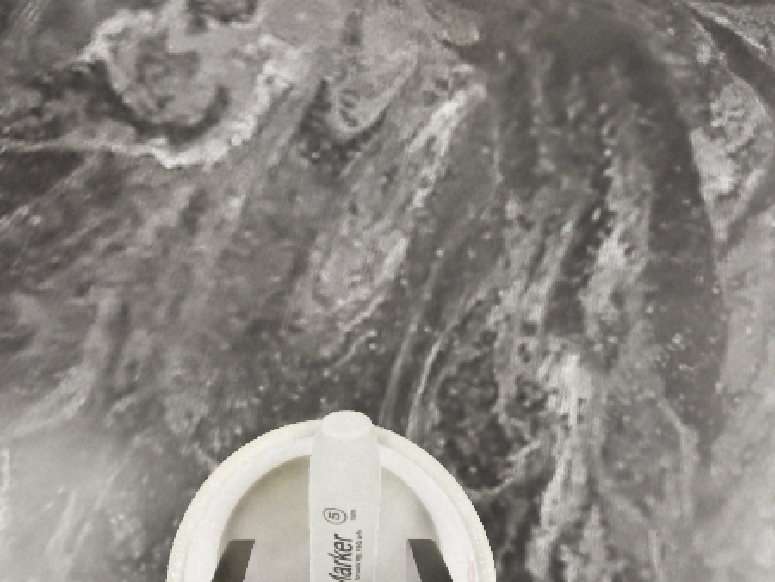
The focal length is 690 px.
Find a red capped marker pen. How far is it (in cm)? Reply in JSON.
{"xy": [331, 498], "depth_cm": 19.4}
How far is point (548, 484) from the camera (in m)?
0.294
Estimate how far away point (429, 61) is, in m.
0.361
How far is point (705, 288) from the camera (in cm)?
32.1
